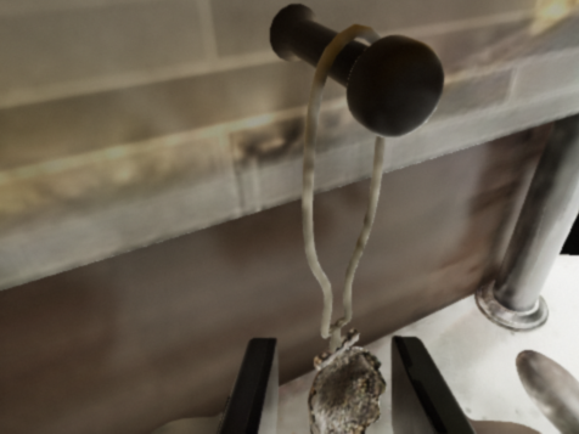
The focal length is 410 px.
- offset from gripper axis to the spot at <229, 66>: 1.0 inches left and 2.9 inches up
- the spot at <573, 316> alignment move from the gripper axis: 6.6 inches right and 2.2 inches down
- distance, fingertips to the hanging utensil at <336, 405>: 2.8 inches
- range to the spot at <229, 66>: 4.0 inches
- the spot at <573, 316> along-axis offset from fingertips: 6.7 inches
